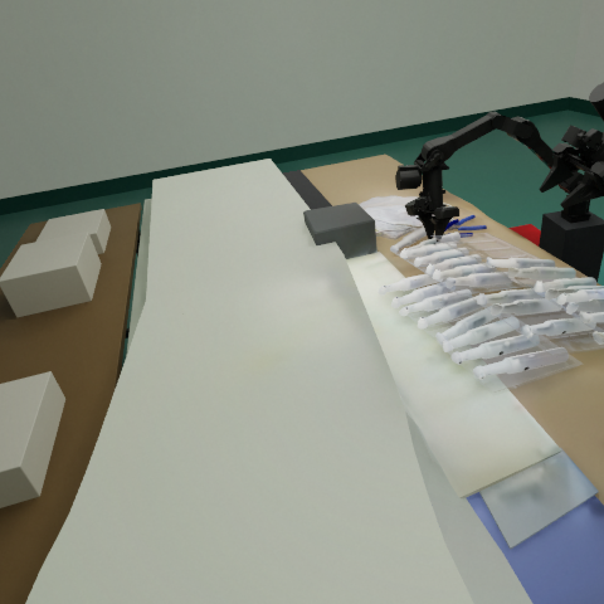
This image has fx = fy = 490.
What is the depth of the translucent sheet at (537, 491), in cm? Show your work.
Actual size ≈ 8.7 cm
Opposite edges: (525, 469), (554, 521)
Size in pixels = sqrt((554 - 525)^2 + (521 - 469)^2) = 60 px
Distance = focal length * actual size / size in pixels = 490 * 8.7 / 60 = 71.0 cm
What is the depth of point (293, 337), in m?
1.01
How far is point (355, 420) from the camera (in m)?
0.79
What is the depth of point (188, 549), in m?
0.62
